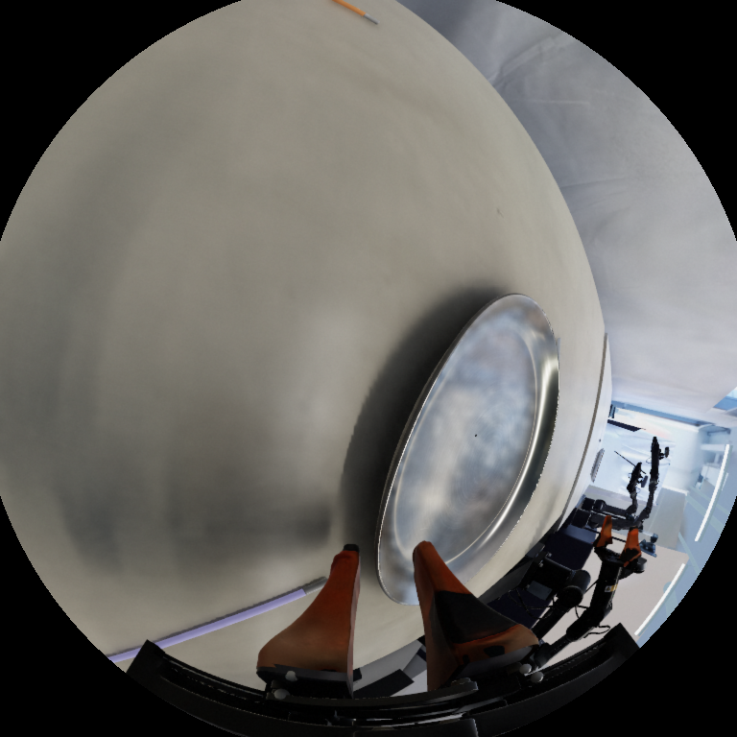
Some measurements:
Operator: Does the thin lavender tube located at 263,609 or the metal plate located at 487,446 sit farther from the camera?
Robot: The metal plate
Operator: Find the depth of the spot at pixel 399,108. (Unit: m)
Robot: 0.107 m
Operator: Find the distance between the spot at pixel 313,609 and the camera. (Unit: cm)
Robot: 6.0 cm
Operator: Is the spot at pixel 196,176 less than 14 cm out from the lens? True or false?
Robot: True
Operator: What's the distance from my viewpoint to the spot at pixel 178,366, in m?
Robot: 0.073 m
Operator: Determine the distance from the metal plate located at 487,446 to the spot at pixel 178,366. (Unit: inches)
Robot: 8.1 in
